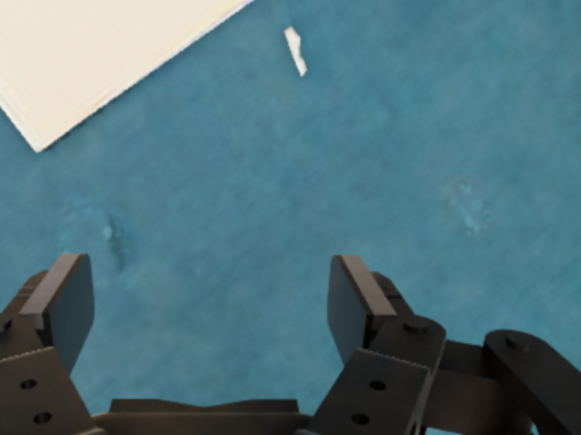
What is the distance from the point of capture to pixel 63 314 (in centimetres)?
12.0

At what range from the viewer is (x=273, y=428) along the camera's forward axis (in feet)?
0.267

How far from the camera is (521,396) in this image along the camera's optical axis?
0.319ft

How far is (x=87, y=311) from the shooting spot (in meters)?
0.142

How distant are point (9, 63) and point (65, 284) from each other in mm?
237

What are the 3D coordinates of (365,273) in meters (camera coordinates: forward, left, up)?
(0.139, -0.018, -0.014)

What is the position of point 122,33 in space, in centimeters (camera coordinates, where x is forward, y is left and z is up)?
(31.1, 9.8, 10.6)

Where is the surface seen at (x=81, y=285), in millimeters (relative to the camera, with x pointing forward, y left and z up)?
(136, 55, -18)

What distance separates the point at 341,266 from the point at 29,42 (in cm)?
25.6

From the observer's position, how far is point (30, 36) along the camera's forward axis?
303 millimetres

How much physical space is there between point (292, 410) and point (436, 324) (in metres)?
0.041

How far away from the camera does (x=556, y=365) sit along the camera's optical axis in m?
0.103

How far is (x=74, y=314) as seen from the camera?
0.422ft

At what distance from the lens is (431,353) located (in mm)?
104

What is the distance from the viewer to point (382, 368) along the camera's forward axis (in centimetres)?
8.9
